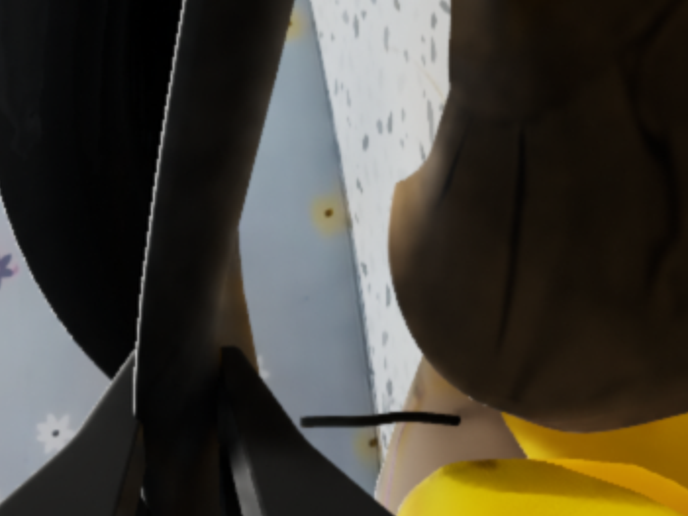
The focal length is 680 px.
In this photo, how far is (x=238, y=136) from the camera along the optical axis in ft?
0.223

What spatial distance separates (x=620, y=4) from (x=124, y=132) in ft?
0.383

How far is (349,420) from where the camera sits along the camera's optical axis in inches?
11.51

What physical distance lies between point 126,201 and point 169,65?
5.0 centimetres

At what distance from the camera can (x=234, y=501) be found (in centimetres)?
9.5

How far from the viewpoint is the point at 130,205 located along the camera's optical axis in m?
0.134

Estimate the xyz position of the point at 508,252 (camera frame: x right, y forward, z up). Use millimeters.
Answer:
(51, 206, 2)

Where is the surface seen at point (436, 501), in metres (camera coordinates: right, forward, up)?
(0.034, 0.226, -0.084)

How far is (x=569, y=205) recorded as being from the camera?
6.83 inches

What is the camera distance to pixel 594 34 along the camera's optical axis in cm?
15.4

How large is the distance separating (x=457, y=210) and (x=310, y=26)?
49.7cm

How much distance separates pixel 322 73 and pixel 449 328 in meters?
0.481

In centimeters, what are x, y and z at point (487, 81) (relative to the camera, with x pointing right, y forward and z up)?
(5.1, 23.0, 6.1)

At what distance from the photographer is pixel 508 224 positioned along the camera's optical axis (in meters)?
0.208

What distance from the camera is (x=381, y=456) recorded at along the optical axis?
0.585m

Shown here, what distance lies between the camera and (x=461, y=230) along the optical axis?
0.803ft
